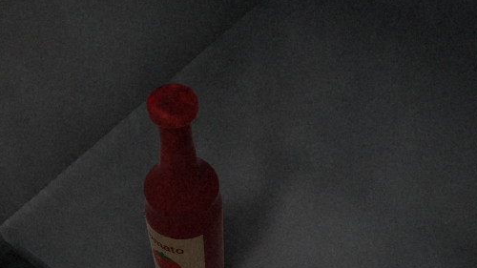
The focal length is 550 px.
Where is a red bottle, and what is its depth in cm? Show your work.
Position in the image: (178, 175)
Endpoints: (144, 193), (219, 190)
Apparent size = sqrt((219 - 144)^2 + (193 - 190)^2) = 75 px
Physical size ≈ 2.8 cm
Distance = focal length * physical size / apparent size = 550 * 2.8 / 75 = 20.5 cm
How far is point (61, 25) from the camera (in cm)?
25.3
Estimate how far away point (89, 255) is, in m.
0.27
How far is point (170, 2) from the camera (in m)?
0.31
